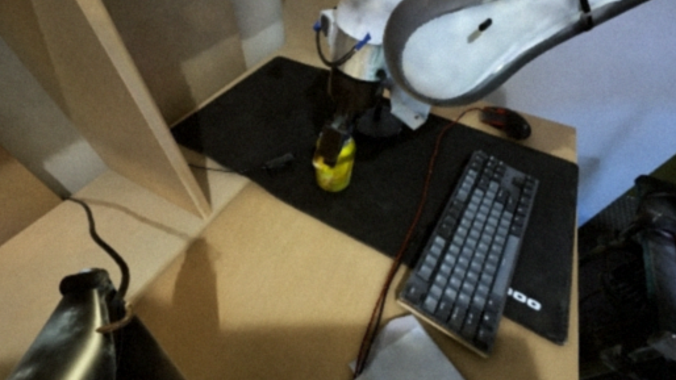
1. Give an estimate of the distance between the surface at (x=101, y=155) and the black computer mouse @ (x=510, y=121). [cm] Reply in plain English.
83.5 cm or so.
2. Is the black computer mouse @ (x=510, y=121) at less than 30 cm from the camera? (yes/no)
No.
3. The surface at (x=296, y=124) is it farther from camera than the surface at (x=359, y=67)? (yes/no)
Yes.
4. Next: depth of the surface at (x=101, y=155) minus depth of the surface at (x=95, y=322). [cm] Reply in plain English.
Just about 37.1 cm.
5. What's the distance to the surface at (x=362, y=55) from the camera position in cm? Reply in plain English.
About 33.1 cm from the camera.
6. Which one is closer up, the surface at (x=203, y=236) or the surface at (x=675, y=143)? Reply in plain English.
Going with the surface at (x=203, y=236).
